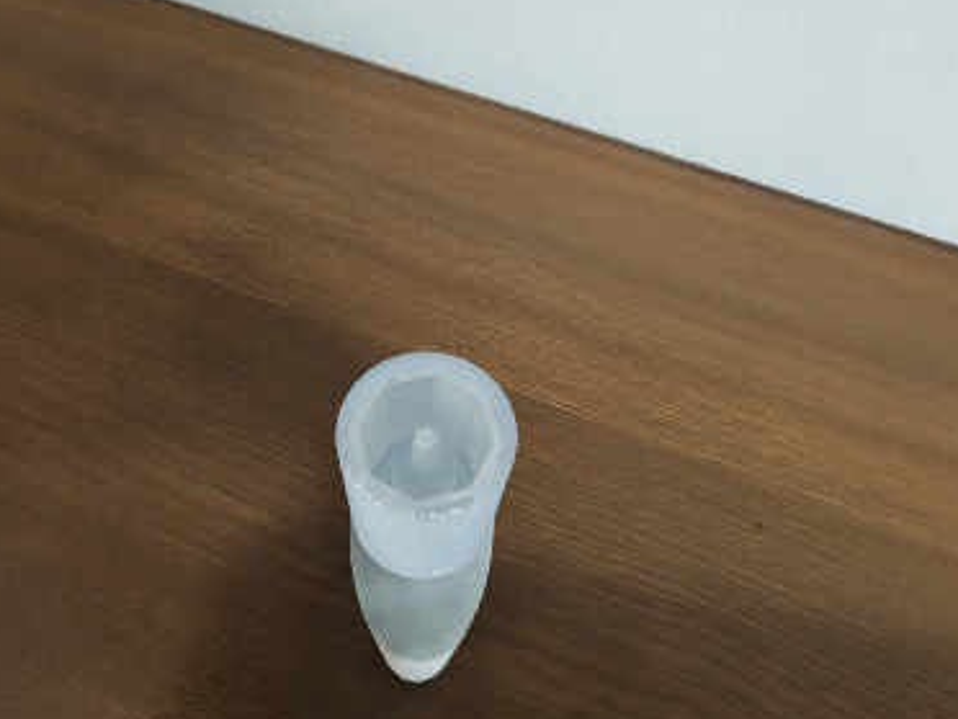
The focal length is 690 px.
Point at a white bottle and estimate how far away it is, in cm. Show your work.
Location: (408, 617)
Edge pixels: (358, 597), (478, 601)
Size in pixels = √((478 − 358)² + (601 − 597)²) = 120 px
True size ≈ 2.5 cm
Distance from the camera = focal length × true size ÷ size in pixels = 690 × 2.5 ÷ 120 = 14.4 cm
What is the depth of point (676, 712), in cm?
22.6
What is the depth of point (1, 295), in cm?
28.6
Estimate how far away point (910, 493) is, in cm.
26.0
